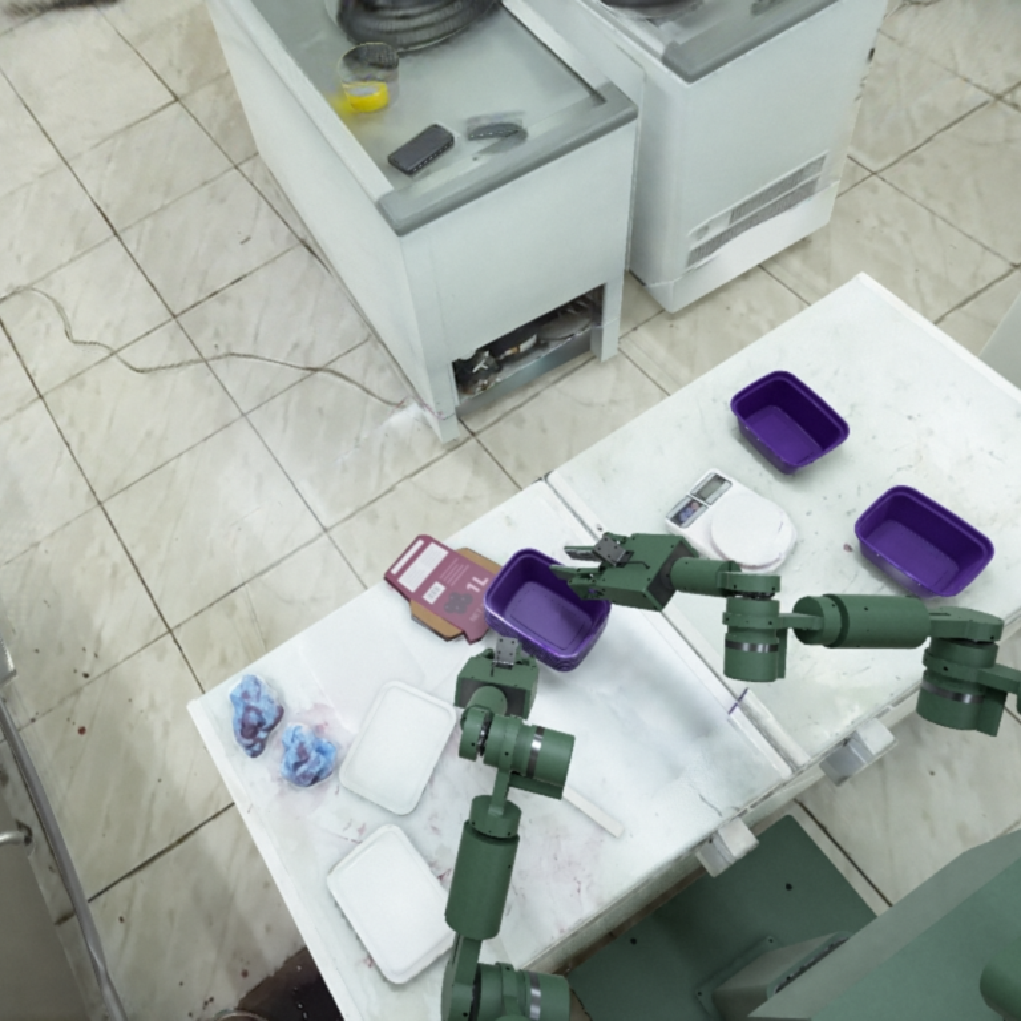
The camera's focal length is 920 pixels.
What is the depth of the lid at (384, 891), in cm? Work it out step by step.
Real size ≈ 18.1 cm
Opposite edges: (354, 848), (433, 959)
Size in the image = √((433 - 354)² + (959 - 848)²) = 136 px
Distance from the camera = focal length × real size / size in the image = 920 × 18.1 / 136 = 122.4 cm
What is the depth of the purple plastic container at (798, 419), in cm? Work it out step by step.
Real size ≈ 16.4 cm
Opposite edges: (749, 384), (821, 455)
Size in the image = √((821 - 749)² + (455 - 384)²) = 101 px
Distance from the camera = focal length × real size / size in the image = 920 × 16.4 / 101 = 149.4 cm
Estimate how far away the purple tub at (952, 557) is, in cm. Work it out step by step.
Real size ≈ 12.7 cm
Opposite edges: (895, 580), (946, 509)
Size in the image = √((946 - 895)² + (580 - 509)²) = 87 px
Distance from the camera = focal length × real size / size in the image = 920 × 12.7 / 87 = 134.3 cm
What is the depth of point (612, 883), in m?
1.257
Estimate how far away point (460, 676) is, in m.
1.130
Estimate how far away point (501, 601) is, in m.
1.398
